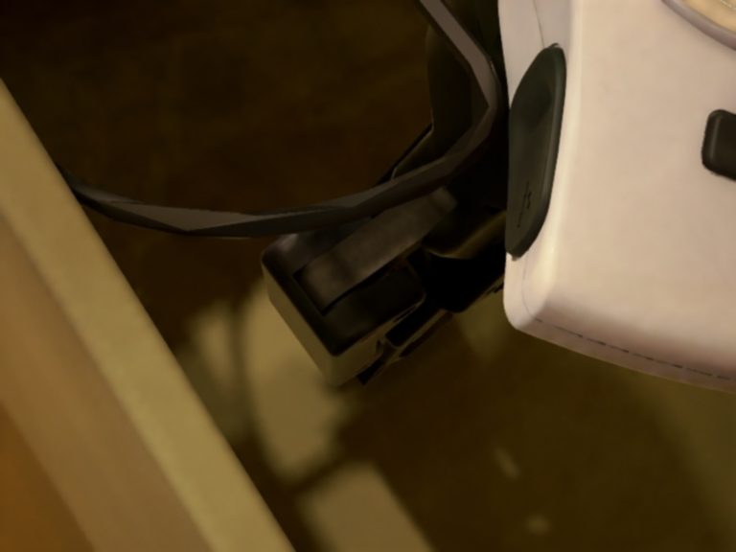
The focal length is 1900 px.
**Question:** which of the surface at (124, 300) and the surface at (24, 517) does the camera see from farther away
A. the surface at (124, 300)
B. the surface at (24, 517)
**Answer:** B.

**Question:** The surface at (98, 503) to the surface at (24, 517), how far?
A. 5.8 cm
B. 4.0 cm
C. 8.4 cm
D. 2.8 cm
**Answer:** A.

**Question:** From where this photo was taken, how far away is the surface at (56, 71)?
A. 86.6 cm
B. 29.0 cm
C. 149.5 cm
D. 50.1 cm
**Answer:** D.

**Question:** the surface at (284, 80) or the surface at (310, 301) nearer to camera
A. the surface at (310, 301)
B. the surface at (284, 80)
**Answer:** A.

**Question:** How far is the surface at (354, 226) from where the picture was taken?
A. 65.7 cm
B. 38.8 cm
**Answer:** B.

